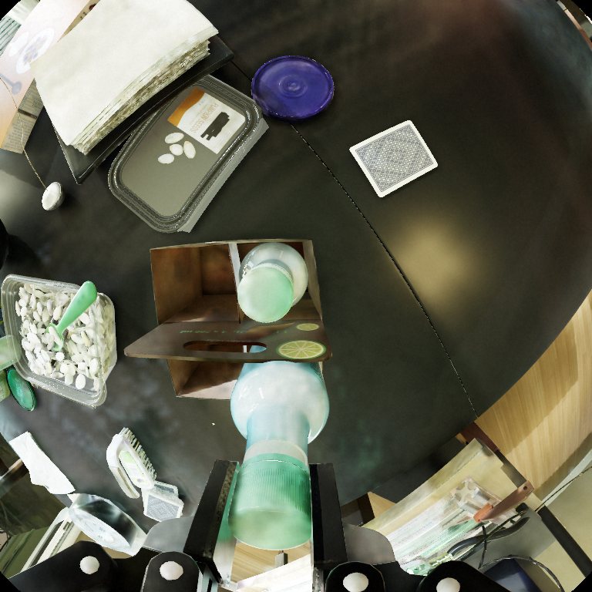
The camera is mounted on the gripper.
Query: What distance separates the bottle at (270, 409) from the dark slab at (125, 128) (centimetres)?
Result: 29.7 centimetres.
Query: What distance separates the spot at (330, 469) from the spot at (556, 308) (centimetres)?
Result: 47.1 centimetres.
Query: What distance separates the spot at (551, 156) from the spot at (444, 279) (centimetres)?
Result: 30.1 centimetres.
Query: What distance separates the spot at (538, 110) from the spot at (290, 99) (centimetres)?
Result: 39.7 centimetres.
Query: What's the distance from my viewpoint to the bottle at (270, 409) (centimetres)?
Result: 10.4 centimetres.
